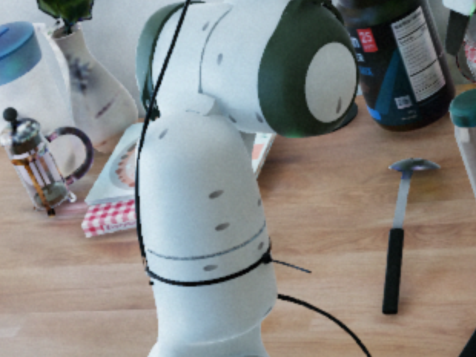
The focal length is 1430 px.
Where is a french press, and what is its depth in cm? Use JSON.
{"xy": [39, 181], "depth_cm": 218.2}
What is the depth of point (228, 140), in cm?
120.9
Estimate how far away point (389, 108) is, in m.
2.03
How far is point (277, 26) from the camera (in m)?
1.20
